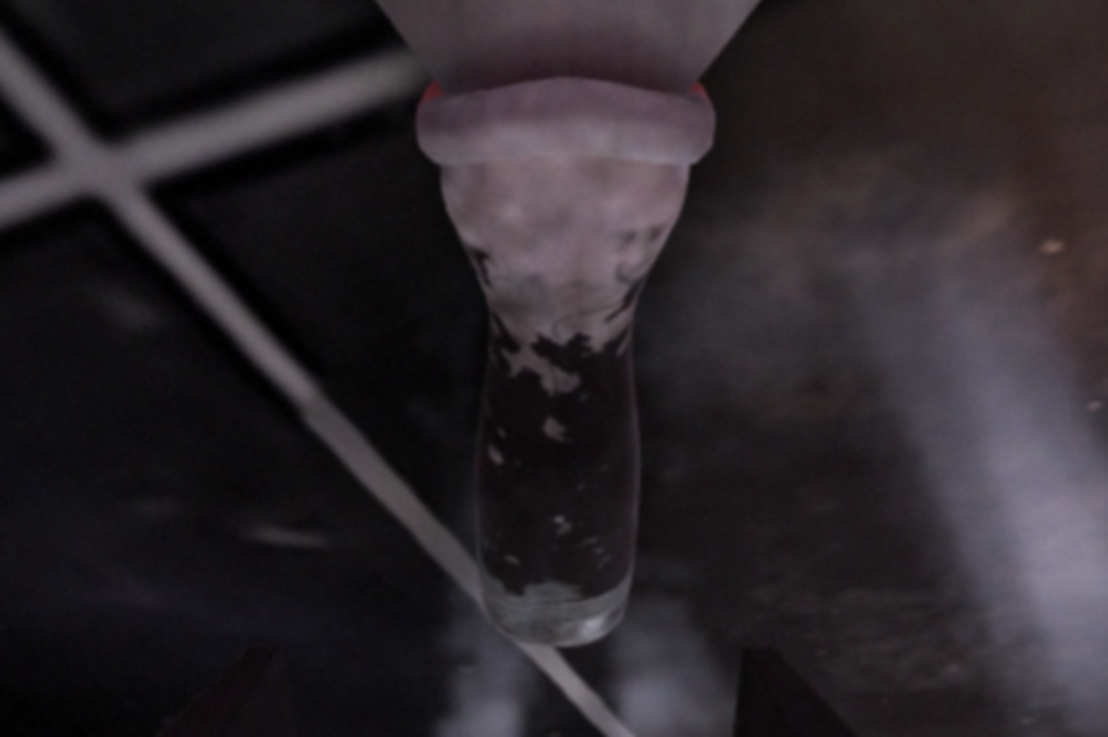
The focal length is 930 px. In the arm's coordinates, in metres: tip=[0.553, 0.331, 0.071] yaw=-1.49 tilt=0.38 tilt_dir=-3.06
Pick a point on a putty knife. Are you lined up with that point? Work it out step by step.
Putty knife: at (561, 144)
Where the gripper would land: (518, 377)
Error right in the image ≈ 0.005 m
Error up in the image ≈ 0.040 m
Image right, in the arm's axes = (cos(yaw), sin(yaw)) = (cos(-1.49), sin(-1.49)) = (0.081, -0.997)
Image up, in the arm's axes = (-sin(yaw), cos(yaw)) = (0.997, 0.081)
Move = error right × image right + error up × image up = 0.005 × (0.081, -0.997) + 0.040 × (0.997, 0.081) = (0.040, -0.002) m
New position = tip + move = (0.553, 0.331) + (0.040, -0.002) = (0.593, 0.329) m
Length of the move = √(0.040² + (-0.002)²) = 0.040 m
Lined up (within 0.02 m)? 0.040 ≥ 0.02, so no
